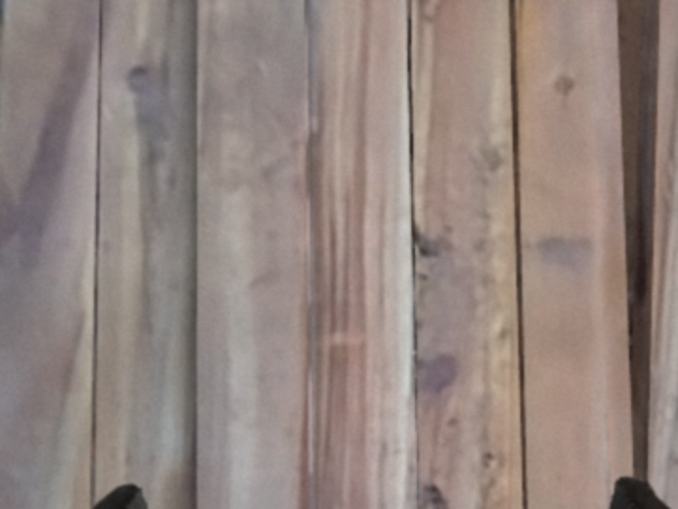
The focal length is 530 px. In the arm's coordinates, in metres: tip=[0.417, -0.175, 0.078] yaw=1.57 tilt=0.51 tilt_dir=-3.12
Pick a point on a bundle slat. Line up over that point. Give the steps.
Bundle slat: at (239, 21)
Where the gripper would land: (392, 338)
Offset right in the picture ~ -0.079 m
Offset up in the picture ~ 0.160 m
Picture right, in the arm's axes = (cos(yaw), sin(yaw)) = (cos(1.57), sin(1.57)) = (0.001, 1.000)
Picture up, in the arm's axes = (-sin(yaw), cos(yaw)) = (-1.000, 0.001)
Move = offset right * picture right + offset up * picture up = -0.079 * (0.001, 1.000) + 0.160 * (-1.000, 0.001) = (-0.160, -0.079) m
Goal = tip + move = (0.417, -0.175) + (-0.160, -0.079) = (0.257, -0.254) m
Distance to move = sqrt((-0.160)**2 + (-0.079)**2) = 0.178 m
Lined up before moving (within 0.02 m)? 0.178 >= 0.02, so no
